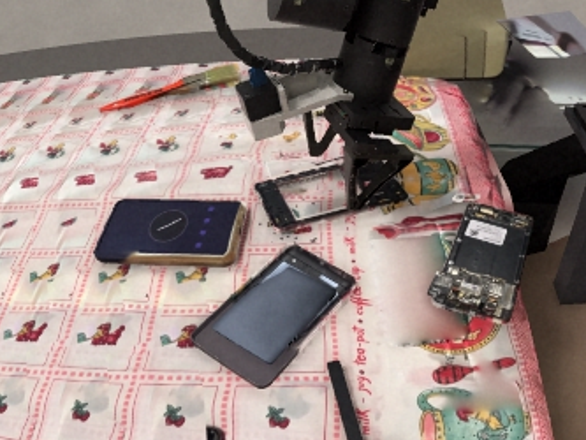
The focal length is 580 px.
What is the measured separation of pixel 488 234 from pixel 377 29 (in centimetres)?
23.2

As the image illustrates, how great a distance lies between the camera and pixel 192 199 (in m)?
0.615

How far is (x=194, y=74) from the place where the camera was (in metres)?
0.849

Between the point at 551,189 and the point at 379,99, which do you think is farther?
the point at 551,189

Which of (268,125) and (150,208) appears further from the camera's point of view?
(150,208)

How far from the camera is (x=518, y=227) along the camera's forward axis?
0.554 m

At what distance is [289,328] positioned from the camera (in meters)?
0.480

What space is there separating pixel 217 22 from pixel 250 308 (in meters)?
0.241

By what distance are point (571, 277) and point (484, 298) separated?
1.132ft

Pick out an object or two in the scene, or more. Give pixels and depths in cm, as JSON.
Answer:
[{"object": "smartphone", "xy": [168, 231], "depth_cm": 58.0}, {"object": "circuit board", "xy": [470, 289], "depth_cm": 49.3}, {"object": "rectangular phone component", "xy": [268, 331], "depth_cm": 47.9}]

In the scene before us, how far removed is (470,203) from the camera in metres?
0.585

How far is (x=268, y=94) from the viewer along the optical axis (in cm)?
46.8

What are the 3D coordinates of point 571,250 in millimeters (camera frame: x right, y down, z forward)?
(393, 42, 755)

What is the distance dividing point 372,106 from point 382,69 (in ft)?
0.111

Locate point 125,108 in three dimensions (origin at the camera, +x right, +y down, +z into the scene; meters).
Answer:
(-0.243, -0.162, 0.808)

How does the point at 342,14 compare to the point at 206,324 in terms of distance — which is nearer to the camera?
the point at 342,14

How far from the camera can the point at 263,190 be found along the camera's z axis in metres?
0.619

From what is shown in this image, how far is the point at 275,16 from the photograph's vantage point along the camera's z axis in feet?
1.430
